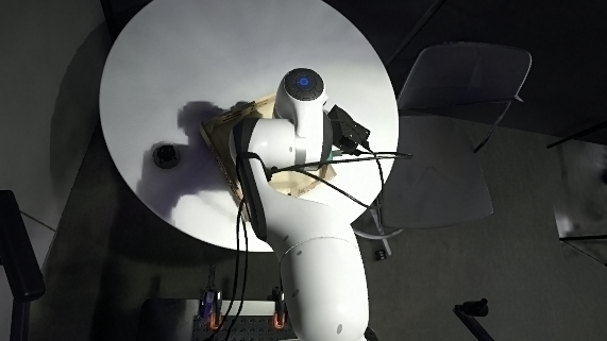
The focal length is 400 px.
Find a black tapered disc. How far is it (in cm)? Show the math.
Pixel: (173, 151)
Opposite edges: (152, 156), (180, 156)
Span in pixels = 180 − 152 = 28 px
True span ≈ 7.3 cm
Distance from the camera = focal length × true span / span in pixels = 400 × 7.3 / 28 = 104.3 cm
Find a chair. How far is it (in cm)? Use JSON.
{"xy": [490, 70], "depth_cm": 141.3}
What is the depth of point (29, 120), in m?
1.400
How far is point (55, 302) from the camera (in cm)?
184.3
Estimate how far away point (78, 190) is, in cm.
201.4
